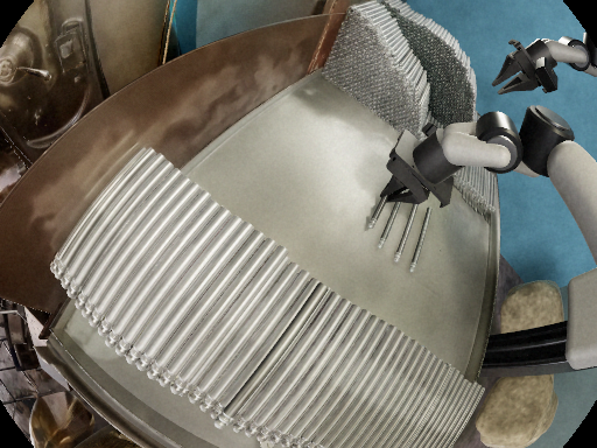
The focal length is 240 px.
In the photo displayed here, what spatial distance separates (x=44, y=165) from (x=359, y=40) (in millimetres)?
515

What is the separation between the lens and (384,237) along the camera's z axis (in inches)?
13.39

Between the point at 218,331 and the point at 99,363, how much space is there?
0.195m

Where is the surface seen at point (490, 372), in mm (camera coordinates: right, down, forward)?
(520, 403, 407)

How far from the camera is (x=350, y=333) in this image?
7.19 inches

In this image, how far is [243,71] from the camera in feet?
0.788

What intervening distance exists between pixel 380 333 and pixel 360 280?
0.130 m

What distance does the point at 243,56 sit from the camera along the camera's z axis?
0.218 meters

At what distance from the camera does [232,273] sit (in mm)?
165

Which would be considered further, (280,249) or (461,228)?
(461,228)

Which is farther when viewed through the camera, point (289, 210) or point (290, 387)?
point (289, 210)

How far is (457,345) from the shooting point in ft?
0.982

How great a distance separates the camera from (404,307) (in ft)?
1.026

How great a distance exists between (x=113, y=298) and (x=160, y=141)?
152mm

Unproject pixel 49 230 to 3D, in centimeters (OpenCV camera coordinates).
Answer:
(-20.0, 0.5, 11.6)

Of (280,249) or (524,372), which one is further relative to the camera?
(524,372)

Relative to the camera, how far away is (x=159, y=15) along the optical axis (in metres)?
0.362
